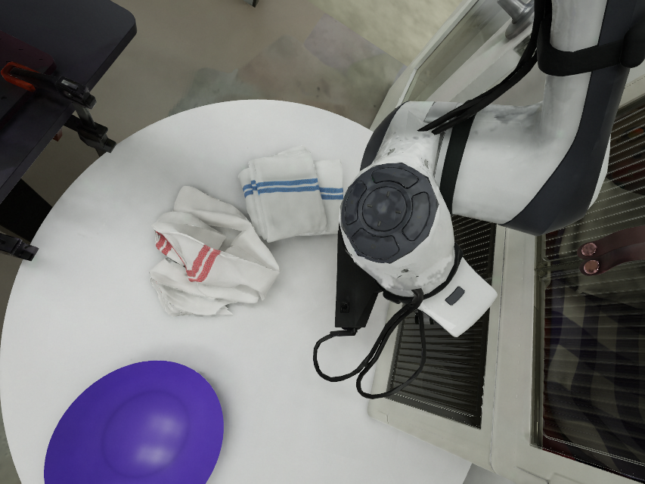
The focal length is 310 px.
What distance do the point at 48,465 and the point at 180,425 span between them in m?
0.147

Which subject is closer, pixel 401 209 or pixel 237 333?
pixel 401 209

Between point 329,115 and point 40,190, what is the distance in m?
1.082

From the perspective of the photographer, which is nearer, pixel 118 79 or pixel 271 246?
pixel 271 246

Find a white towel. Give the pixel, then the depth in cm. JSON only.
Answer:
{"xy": [283, 178], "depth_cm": 59.0}

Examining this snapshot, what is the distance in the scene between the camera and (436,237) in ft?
0.692

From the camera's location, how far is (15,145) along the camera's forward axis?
1.333 feet

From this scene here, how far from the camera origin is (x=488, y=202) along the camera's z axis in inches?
9.58

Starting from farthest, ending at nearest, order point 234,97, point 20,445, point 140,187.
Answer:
point 234,97, point 140,187, point 20,445

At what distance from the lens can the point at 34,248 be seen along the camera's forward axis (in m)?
0.450

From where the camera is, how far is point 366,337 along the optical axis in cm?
61.8

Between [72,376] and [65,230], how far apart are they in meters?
0.215

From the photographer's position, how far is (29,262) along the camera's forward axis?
1.475 feet

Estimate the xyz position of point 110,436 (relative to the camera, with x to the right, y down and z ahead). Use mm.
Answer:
(-293, 268, 430)

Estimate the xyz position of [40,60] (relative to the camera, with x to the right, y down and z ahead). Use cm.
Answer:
(-39.2, -25.2, 43.4)

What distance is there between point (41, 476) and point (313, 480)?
375 mm

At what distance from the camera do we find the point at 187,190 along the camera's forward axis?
1.775 ft

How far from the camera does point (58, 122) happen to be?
1.439 feet
